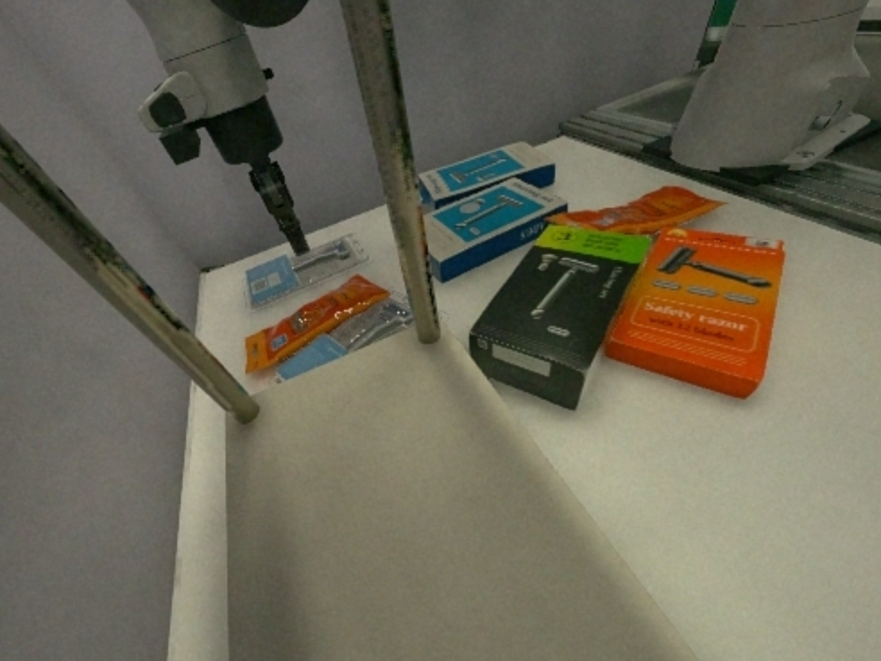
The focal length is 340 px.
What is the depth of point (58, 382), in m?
0.258
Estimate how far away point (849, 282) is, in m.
0.313
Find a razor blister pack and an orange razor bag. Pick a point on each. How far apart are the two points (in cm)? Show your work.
Razor blister pack: at (290, 282), depth ≈ 48.5 cm
Orange razor bag: at (341, 309), depth ≈ 39.9 cm
Gap across the image ≈ 9.8 cm
Depth gap = 48.5 − 39.9 = 8.6 cm
Total distance = √(gap across the image² + depth gap²) = √(9.8² + 8.6²) = 13.0 cm
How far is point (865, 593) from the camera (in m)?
0.186
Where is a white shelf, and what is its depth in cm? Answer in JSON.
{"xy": [380, 608], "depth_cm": 17.3}
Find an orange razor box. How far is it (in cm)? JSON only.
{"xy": [720, 280], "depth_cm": 31.4}
